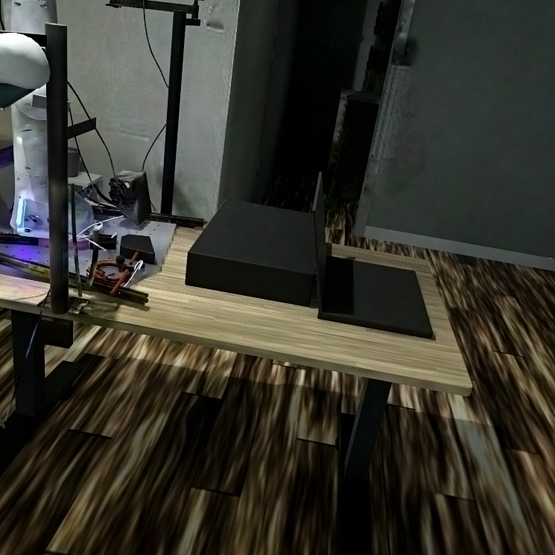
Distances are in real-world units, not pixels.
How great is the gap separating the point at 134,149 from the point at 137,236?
139.9 centimetres

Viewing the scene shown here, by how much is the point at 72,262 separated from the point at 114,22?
1.62m

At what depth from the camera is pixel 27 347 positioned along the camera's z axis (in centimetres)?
164.0

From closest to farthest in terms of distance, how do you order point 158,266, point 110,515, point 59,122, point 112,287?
point 59,122 < point 112,287 < point 158,266 < point 110,515

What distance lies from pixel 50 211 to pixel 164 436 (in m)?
1.10

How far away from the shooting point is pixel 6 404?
77.66 inches

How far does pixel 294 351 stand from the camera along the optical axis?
45.34 inches

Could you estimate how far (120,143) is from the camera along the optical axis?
2.73 metres

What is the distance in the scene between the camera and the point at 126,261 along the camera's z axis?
4.576 feet

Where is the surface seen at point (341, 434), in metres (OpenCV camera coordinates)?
(0.212, 0.519, 1.890)

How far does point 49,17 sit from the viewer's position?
1.25 m

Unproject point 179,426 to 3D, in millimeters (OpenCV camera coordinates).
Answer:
(-343, 521, 1998)

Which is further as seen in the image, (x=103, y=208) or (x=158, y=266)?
(x=103, y=208)

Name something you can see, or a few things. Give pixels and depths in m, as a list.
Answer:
- orange cord [118,281]: 1.279 m
- laptop [357,302]: 1.354 m

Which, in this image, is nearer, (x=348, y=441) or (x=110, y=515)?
(x=110, y=515)

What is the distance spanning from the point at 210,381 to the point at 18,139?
1234 millimetres

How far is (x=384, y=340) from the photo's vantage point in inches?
49.17

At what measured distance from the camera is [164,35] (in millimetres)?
2515
